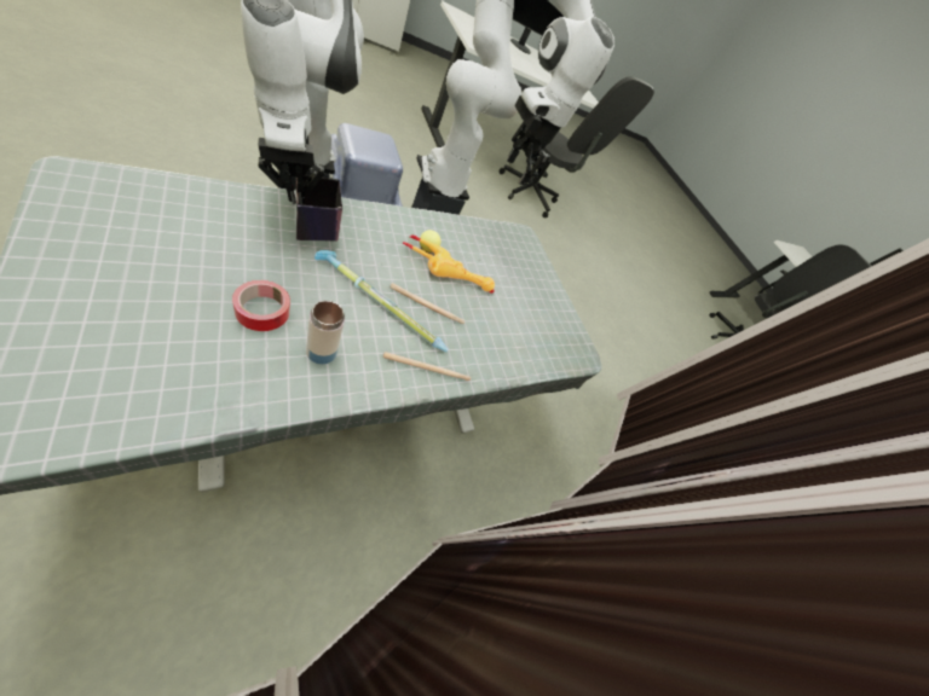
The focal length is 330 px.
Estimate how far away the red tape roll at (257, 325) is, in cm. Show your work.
True span ≈ 11.3 cm
Opposite edges: (261, 280), (261, 330)
Span in pixels = 330 − 280 = 50 px
Depth = focal length × true span ÷ span in pixels = 330 × 11.3 ÷ 50 = 74.6 cm
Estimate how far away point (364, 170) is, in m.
1.148
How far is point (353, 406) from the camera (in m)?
0.714
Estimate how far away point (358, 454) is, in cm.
135.8
